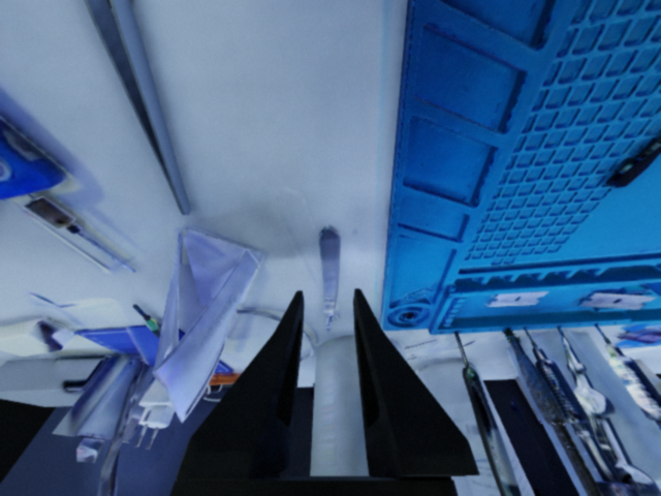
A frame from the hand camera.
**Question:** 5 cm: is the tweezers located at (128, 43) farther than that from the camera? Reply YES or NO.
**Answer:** YES

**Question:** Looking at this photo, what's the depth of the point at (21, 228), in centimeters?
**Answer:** I'd estimate 13 cm.

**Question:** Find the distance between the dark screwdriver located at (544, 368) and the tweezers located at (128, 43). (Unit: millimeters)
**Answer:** Around 298 mm, point to point.

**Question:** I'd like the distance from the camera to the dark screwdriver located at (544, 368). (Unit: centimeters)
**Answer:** It's 17 cm away.

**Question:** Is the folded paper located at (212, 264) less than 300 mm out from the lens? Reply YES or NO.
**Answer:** YES

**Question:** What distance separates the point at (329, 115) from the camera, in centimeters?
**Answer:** Around 9 cm.

